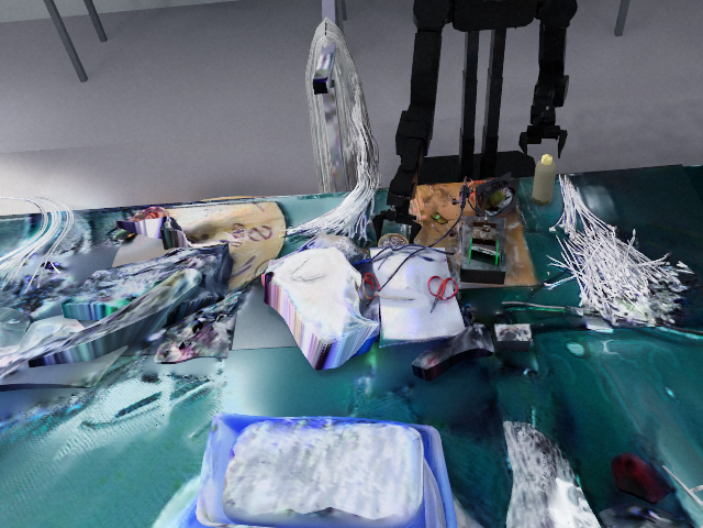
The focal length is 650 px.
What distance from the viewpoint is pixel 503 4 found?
6.797ft

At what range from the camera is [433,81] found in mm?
2132

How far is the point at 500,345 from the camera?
1.727 meters

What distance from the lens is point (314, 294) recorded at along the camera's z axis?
175.4 centimetres

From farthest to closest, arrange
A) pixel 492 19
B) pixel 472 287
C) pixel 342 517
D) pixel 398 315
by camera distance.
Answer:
pixel 492 19 → pixel 472 287 → pixel 398 315 → pixel 342 517

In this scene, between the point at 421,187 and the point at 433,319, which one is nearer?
the point at 433,319

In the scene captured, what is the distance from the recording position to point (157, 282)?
6.302 ft

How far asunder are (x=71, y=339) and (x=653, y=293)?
1592 mm

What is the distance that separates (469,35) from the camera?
228.8 cm

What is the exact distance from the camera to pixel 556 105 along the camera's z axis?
91.18 inches

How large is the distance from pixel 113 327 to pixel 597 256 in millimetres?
1383

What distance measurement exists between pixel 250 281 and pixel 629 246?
3.697 feet

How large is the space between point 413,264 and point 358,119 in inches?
24.75

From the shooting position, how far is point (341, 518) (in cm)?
131.2

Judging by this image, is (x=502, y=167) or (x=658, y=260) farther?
(x=502, y=167)

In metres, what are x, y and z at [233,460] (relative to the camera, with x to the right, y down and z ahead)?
(-0.258, 0.429, 1.422)

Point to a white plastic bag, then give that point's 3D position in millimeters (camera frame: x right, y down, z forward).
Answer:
[322,314], at (-77, 131, 1709)

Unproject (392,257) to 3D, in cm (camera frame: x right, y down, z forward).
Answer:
(12.0, -1.8, 189.8)
